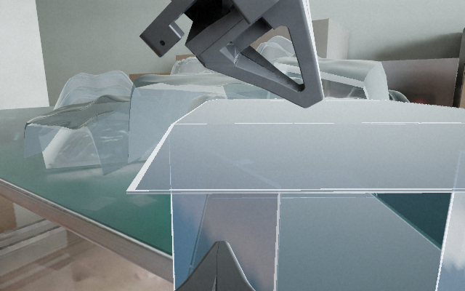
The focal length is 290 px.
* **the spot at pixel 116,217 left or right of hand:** left
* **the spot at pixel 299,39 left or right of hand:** right
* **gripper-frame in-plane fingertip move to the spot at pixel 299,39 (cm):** right: 4.0, up: 7.2
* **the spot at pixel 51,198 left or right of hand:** left
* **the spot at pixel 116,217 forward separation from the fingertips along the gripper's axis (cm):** 14.1
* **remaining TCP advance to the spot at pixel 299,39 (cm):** 8.4
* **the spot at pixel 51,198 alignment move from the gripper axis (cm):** left: 18.3, down: 8.2
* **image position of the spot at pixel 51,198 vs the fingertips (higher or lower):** higher
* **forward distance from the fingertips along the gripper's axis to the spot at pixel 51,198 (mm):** 184
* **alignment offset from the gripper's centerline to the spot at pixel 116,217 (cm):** left: 9.9, down: 7.6
